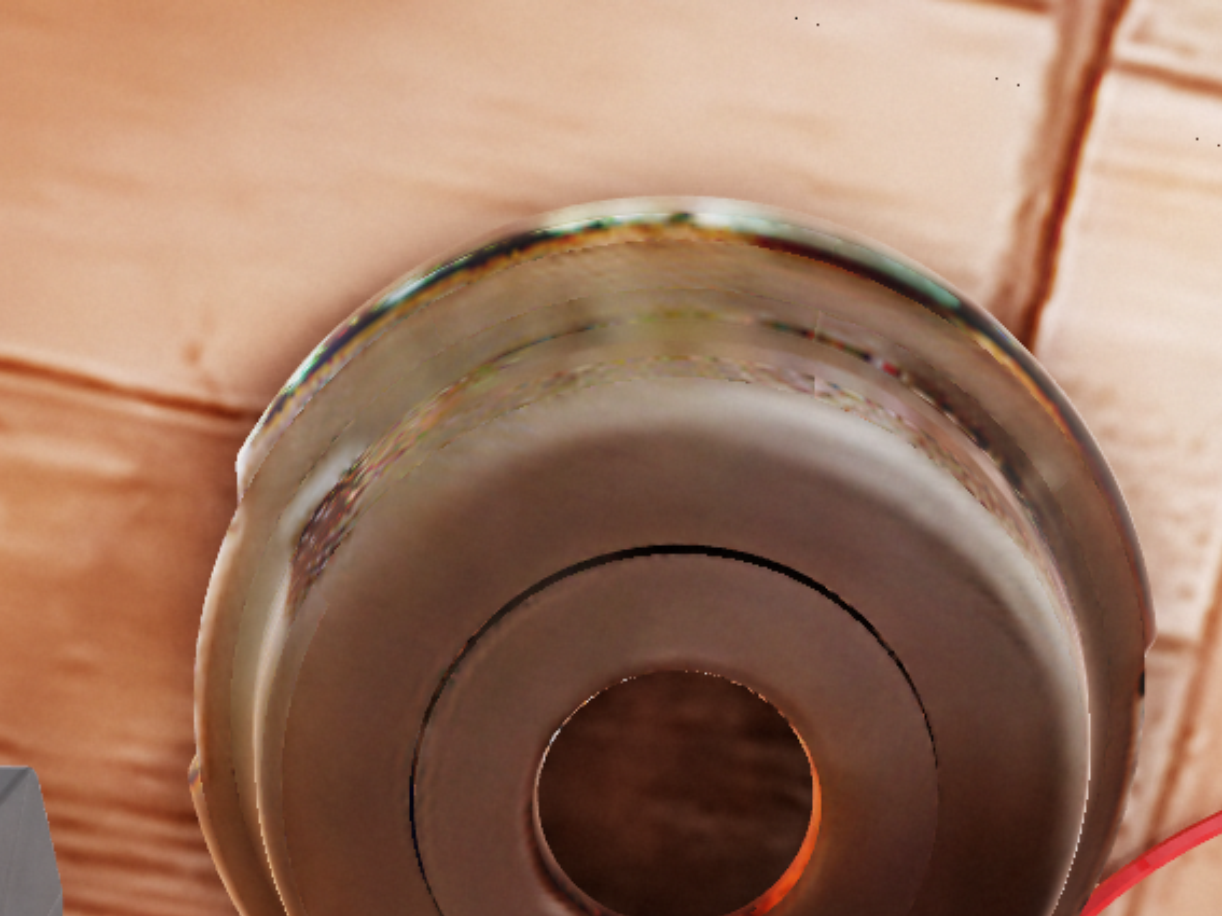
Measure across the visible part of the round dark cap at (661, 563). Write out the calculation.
Actual size ~ 7.8 cm
Opposite edges: (215, 563), (1144, 563)
Size in pixels = 1144 - 215 = 929 px
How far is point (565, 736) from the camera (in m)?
0.180
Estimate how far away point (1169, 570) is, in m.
0.177
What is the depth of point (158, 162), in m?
0.169
